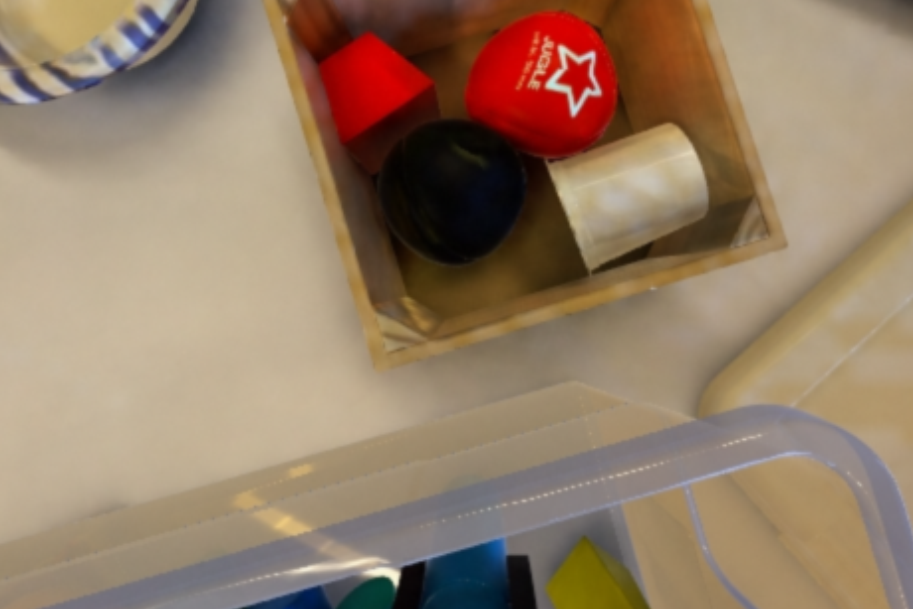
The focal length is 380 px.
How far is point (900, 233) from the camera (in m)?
0.170
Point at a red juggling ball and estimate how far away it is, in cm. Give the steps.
Position in the image: (530, 72)
Edge pixels: (486, 43), (609, 124)
Apparent span = sqrt((609 - 486)**2 + (124 - 43)**2) = 147 px
True span ~ 5.3 cm
Distance = focal length * true span / apparent span = 380 * 5.3 / 147 = 13.7 cm
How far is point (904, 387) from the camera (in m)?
0.169
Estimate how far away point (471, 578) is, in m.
0.113
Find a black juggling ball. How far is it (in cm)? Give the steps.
Position in the image: (441, 207)
Edge pixels: (385, 157), (515, 222)
Apparent span = sqrt((515 - 385)**2 + (222 - 157)**2) = 145 px
True span ~ 5.2 cm
Distance = focal length * true span / apparent span = 380 * 5.2 / 145 = 13.6 cm
